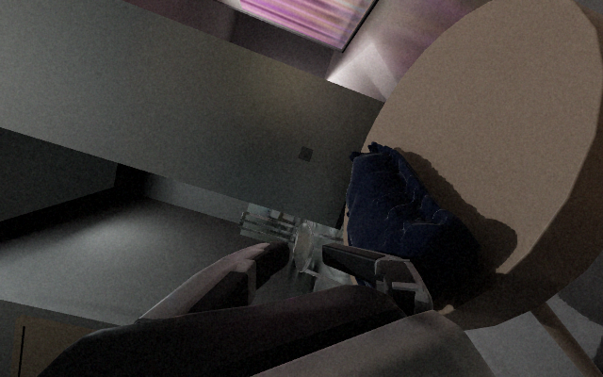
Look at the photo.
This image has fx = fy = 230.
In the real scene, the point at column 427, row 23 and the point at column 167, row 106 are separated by 1.71 metres, point to point.
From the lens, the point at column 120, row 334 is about 0.06 metres away.
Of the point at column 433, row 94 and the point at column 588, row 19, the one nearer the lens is the point at column 588, row 19.
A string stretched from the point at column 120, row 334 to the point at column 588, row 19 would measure 0.26 metres.
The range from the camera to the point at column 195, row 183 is 1.64 metres.
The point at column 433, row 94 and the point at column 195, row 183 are 1.64 metres apart.
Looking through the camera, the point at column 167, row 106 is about 1.51 metres away.
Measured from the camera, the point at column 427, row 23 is 1.42 metres away.
